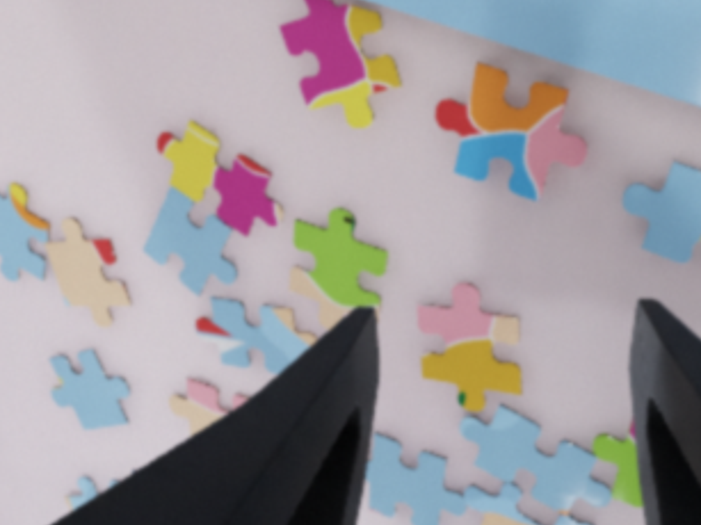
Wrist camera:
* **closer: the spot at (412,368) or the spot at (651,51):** The spot at (651,51)
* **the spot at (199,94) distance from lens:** 200 mm
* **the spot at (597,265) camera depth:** 162 mm
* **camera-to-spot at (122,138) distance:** 220 mm
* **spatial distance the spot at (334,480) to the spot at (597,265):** 84 mm
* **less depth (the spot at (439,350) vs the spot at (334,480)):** The spot at (334,480)
